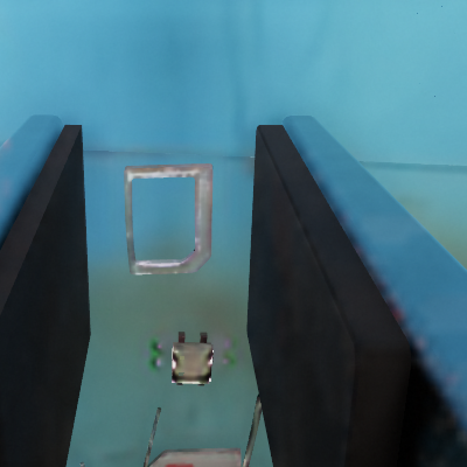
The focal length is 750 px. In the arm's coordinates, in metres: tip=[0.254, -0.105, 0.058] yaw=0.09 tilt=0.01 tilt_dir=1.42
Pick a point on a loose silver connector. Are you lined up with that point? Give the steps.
Loose silver connector: at (192, 361)
Going straight down, the gripper lands at: (171, 202)
Error right in the picture ≈ 0.004 m
Error up in the picture ≈ -0.023 m
Picture right, in the arm's axes = (cos(yaw), sin(yaw)) = (cos(0.09), sin(0.09)) = (0.996, 0.090)
Picture up, in the arm's axes = (-sin(yaw), cos(yaw)) = (-0.090, 0.996)
Move = error right × picture right + error up × picture up = 0.004 × (0.996, 0.090) + (-0.023) × (-0.090, 0.996) = (0.006, -0.023) m
Target = tip + move = (0.254, -0.105) + (0.006, -0.023) = (0.260, -0.128) m
Length of the move = √(0.006² + (-0.023)²) = 0.024 m
Lined up (within 0.02 m)? 0.024 ≥ 0.02, so no
